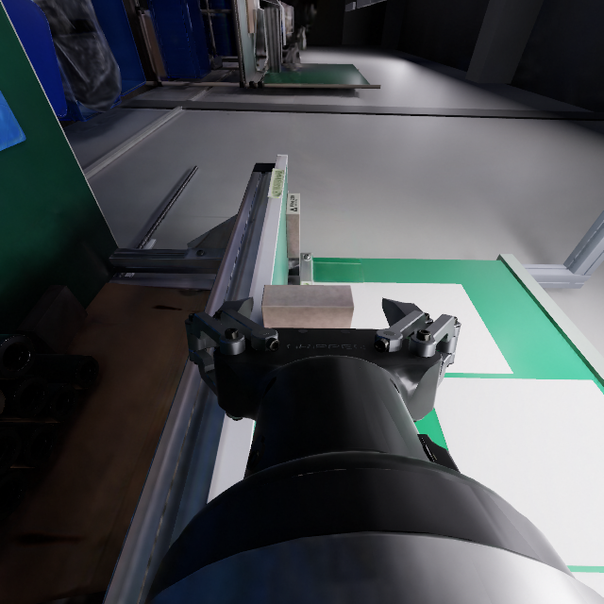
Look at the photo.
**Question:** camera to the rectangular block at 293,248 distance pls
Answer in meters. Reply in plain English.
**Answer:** From where the picture was taken, the rectangular block at 293,248 is about 0.564 meters away.

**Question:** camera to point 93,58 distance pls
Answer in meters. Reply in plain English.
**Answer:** From where the picture was taken, point 93,58 is about 1.366 meters away.

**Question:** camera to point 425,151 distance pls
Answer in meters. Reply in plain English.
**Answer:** From where the picture was taken, point 425,151 is about 1.459 meters away.

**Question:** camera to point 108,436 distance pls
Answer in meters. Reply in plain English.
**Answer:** From where the picture was taken, point 108,436 is about 0.408 meters away.

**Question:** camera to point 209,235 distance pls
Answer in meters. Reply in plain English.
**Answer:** From where the picture was taken, point 209,235 is about 0.640 meters away.

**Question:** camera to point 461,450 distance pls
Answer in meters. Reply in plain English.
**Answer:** From where the picture was taken, point 461,450 is about 0.368 meters away.

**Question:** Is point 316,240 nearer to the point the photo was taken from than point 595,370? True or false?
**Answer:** false

